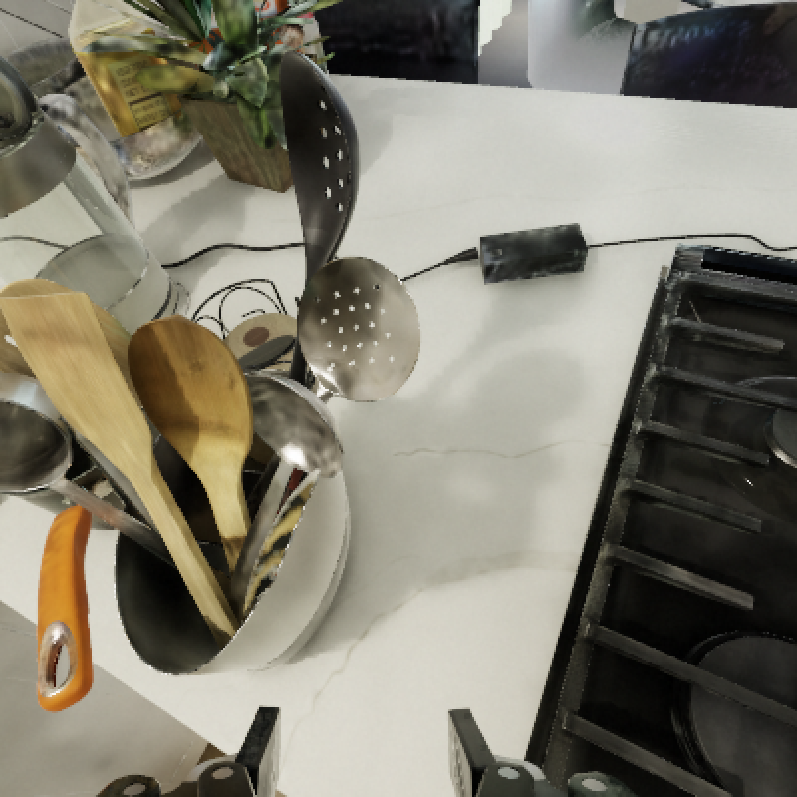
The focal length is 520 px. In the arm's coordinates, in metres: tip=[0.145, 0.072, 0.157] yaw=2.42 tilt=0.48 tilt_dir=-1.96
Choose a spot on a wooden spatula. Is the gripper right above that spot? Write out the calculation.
Wooden spatula: pixel (82, 353)
Going straight down, the gripper lands at: (420, 739)
Offset right in the picture ≈ -0.121 m
Offset up in the picture ≈ 0.142 m
Picture right, in the arm's axes = (cos(yaw), sin(yaw)) = (cos(2.42), sin(2.42)) = (-0.751, 0.661)
Picture up, in the arm's axes = (-sin(yaw), cos(yaw)) = (-0.661, -0.751)
Move = offset right * picture right + offset up * picture up = -0.121 * (-0.751, 0.661) + 0.142 * (-0.661, -0.751) = (-0.003, -0.187) m
Goal = tip + move = (0.145, 0.072) + (-0.003, -0.187) = (0.142, -0.115) m
Length of the move = sqrt((-0.003)^2 + (-0.187)^2) = 0.187 m
Lined up (within 0.02 m)? 0.187 >= 0.02, so no
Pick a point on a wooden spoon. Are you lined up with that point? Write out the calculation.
Wooden spoon: pixel (174, 347)
Going straight down, the gripper lands at: (420, 739)
Offset right in the picture ≈ -0.085 m
Offset up in the picture ≈ 0.151 m
Picture right, in the arm's axes = (cos(yaw), sin(yaw)) = (cos(2.42), sin(2.42)) = (-0.751, 0.661)
Picture up, in the arm's axes = (-sin(yaw), cos(yaw)) = (-0.661, -0.751)
Move = offset right * picture right + offset up * picture up = -0.085 * (-0.751, 0.661) + 0.151 * (-0.661, -0.751) = (-0.036, -0.170) m
Goal = tip + move = (0.145, 0.072) + (-0.036, -0.170) = (0.109, -0.098) m
Length of the move = sqrt((-0.036)^2 + (-0.170)^2) = 0.174 m
Lined up (within 0.02 m)? 0.174 >= 0.02, so no
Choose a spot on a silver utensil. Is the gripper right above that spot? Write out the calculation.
Silver utensil: pixel (265, 566)
Going straight down, the gripper lands at: (420, 739)
Offset right in the picture ≈ -0.048 m
Offset up in the picture ≈ 0.063 m
Picture right, in the arm's axes = (cos(yaw), sin(yaw)) = (cos(2.42), sin(2.42)) = (-0.751, 0.661)
Picture up, in the arm's axes = (-sin(yaw), cos(yaw)) = (-0.661, -0.751)
Move = offset right * picture right + offset up * picture up = -0.048 * (-0.751, 0.661) + 0.063 * (-0.661, -0.751) = (-0.006, -0.079) m
Goal = tip + move = (0.145, 0.072) + (-0.006, -0.079) = (0.139, -0.007) m
Length of the move = sqrt((-0.006)^2 + (-0.079)^2) = 0.079 m
Lined up (within 0.02 m)? 0.079 >= 0.02, so no
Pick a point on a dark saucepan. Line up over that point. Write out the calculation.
Dark saucepan: pixel (54, 616)
Going straight down, the gripper lands at: (420, 739)
Offset right in the picture ≈ -0.200 m
Offset up in the picture ≈ 0.060 m
Picture right, in the arm's axes = (cos(yaw), sin(yaw)) = (cos(2.42), sin(2.42)) = (-0.751, 0.661)
Picture up, in the arm's axes = (-sin(yaw), cos(yaw)) = (-0.661, -0.751)
Move = offset right * picture right + offset up * picture up = -0.200 * (-0.751, 0.661) + 0.060 * (-0.661, -0.751) = (0.111, -0.177) m
Goal = tip + move = (0.145, 0.072) + (0.111, -0.177) = (0.256, -0.105) m
Length of the move = sqrt(0.111^2 + (-0.177)^2) = 0.209 m
Already lined up (within 0.02 m)? 0.209 >= 0.02, so no
